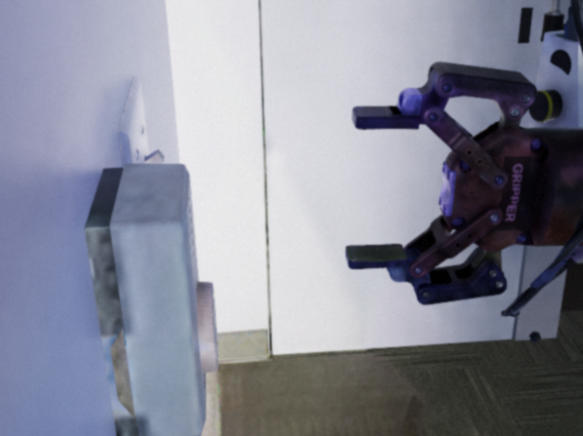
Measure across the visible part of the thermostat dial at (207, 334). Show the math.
Actual span ≈ 4.3 cm
Opposite edges: (204, 281), (210, 371)
Apparent span = √((210 - 204)² + (371 - 281)²) = 90 px
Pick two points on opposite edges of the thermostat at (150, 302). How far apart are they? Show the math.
Actual span ≈ 4.3 cm
Opposite edges: (96, 307), (197, 298)
Apparent span = √((197 - 96)² + (307 - 298)²) = 101 px
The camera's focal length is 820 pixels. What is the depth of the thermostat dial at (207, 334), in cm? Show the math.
Depth = focal length · actual span / apparent span = 820 · 4.3 / 90 = 39.2 cm
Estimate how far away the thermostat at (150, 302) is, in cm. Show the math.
Depth = focal length · actual span / apparent span = 820 · 4.3 / 101 = 34.9 cm
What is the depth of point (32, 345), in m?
0.235
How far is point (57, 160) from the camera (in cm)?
28.5
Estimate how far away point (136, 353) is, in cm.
35.9
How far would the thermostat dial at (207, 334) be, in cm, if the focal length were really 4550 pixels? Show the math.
Depth = focal length · actual span / apparent span = 4550 · 4.3 / 90 = 217.4 cm
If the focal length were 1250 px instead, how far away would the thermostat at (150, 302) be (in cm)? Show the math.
Depth = focal length · actual span / apparent span = 1250 · 4.3 / 101 = 53.2 cm
